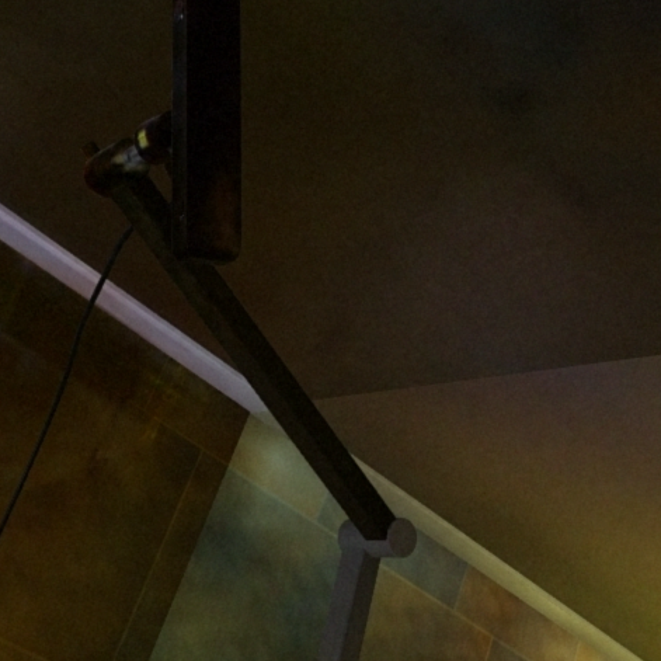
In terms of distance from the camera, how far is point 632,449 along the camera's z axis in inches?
72.60

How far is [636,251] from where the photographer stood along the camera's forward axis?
4.510 ft

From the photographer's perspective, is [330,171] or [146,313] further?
[146,313]

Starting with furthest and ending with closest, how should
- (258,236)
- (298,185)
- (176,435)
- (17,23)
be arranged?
(176,435) > (258,236) > (298,185) > (17,23)

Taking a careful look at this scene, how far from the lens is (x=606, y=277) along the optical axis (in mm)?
1442

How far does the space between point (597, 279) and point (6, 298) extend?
1036 millimetres

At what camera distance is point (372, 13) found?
1173mm

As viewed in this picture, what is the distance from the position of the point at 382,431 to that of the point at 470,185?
33.59 inches

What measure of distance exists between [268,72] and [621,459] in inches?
37.98

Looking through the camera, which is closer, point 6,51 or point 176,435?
point 6,51

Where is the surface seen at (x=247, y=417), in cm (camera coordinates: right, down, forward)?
(-16.9, 17.8, 225.0)

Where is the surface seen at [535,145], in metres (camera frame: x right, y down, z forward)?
(0.232, -0.209, 1.267)

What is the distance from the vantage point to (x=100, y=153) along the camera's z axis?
723mm

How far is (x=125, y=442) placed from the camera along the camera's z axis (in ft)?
6.738

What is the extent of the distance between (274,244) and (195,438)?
0.633m

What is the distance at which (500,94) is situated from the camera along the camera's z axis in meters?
1.215

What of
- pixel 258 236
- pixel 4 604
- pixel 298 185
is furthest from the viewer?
pixel 4 604

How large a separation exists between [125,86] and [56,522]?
857mm

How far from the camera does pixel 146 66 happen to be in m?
1.383

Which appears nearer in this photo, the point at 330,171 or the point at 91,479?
the point at 330,171

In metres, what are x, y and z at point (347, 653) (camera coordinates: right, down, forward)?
(0.013, 0.239, 0.811)

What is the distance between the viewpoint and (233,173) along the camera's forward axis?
0.633 metres

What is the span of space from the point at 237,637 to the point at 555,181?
48.75 inches
